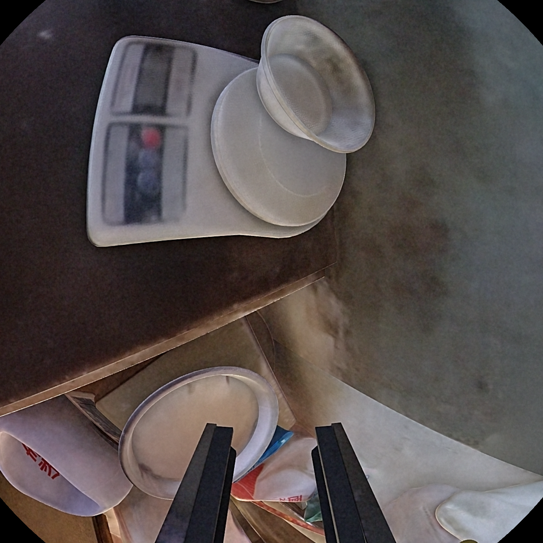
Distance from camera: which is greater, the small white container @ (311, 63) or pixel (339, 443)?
The small white container @ (311, 63)
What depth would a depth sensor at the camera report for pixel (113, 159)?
4.6 in
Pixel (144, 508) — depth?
11.1 in
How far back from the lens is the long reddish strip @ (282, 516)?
23.1 in
